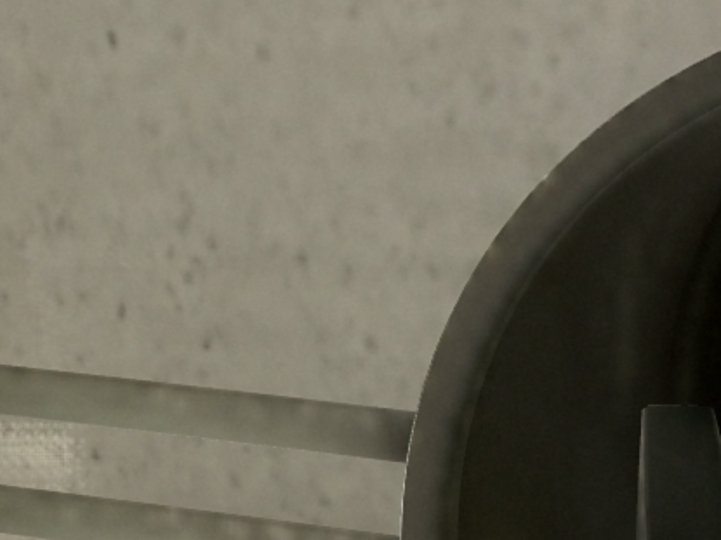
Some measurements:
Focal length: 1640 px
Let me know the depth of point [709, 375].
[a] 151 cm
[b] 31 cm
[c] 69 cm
[b] 31 cm

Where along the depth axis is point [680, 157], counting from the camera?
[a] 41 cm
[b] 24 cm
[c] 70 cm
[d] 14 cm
[b] 24 cm

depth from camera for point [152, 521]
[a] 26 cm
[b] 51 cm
[a] 26 cm

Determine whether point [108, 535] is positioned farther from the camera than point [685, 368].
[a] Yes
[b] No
[b] No

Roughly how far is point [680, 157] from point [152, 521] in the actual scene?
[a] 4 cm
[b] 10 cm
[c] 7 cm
[b] 10 cm

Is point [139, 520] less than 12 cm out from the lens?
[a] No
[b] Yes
[a] No

